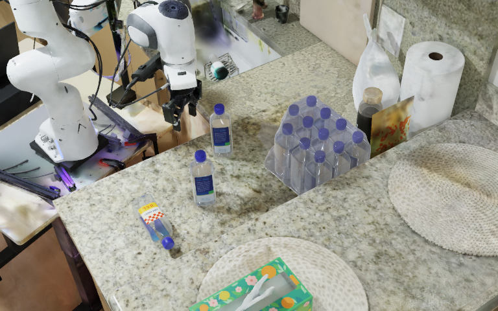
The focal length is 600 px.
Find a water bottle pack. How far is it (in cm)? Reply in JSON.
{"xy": [312, 156], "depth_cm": 158.2}
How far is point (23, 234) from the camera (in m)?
1.802
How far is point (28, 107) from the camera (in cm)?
224.1
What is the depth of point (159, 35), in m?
1.404
